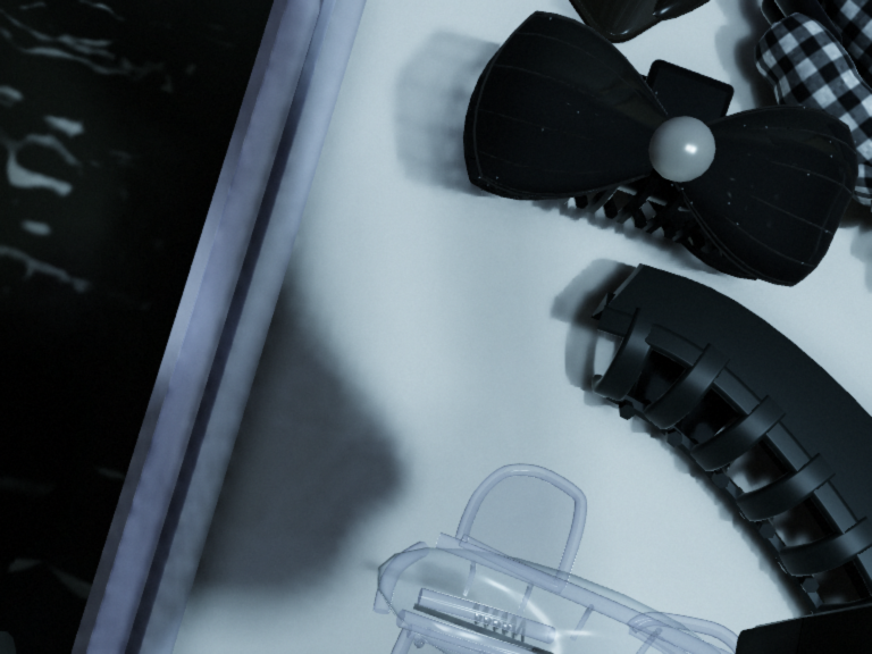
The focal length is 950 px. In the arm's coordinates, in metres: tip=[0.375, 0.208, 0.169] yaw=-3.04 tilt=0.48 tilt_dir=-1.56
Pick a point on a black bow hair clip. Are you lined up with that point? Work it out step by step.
Black bow hair clip: pixel (790, 159)
Spot straight below the gripper: (381, 535)
Gap right in the image ≈ 0.072 m
Gap up in the image ≈ 0.067 m
Image right, in the arm's axes = (cos(yaw), sin(yaw)) = (cos(-3.04), sin(-3.04)) = (-0.995, -0.101)
Image up, in the arm's axes = (-sin(yaw), cos(yaw)) = (0.101, -0.995)
Move = gap right × image right + gap up × image up = 0.072 × (-0.995, -0.101) + 0.067 × (0.101, -0.995) = (-0.065, -0.074) m
Goal = tip + move = (0.375, 0.208) + (-0.065, -0.074) = (0.310, 0.134) m
Distance to move = √((-0.065)² + (-0.074)²) = 0.098 m
Lined up (within 0.02 m)? 0.098 ≥ 0.02, so no
